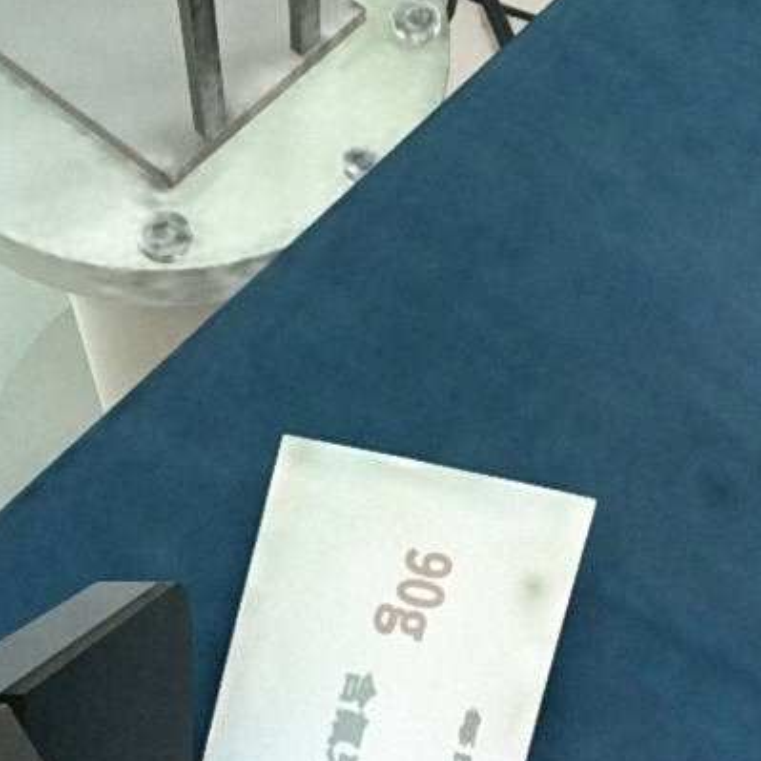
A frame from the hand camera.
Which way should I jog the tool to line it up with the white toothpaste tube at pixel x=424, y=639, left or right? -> Left!
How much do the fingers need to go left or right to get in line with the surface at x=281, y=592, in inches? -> From here, 1.9 in to the left.
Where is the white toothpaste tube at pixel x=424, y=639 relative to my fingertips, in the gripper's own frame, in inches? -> Move the gripper 1.0 in to the left, 0.8 in down and 4.2 in forward.
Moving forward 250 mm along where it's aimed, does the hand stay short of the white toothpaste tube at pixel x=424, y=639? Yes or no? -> no
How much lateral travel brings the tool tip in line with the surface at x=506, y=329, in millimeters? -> 15 mm to the left, approximately.
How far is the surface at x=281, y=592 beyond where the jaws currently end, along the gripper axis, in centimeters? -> Roughly 10.9 cm.
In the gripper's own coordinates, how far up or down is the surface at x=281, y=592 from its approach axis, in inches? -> The up/down offset of the surface at x=281, y=592 from the tool axis, in the gripper's frame, is 0.5 in down.
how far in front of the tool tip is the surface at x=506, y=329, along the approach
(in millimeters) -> Something like 146 mm.
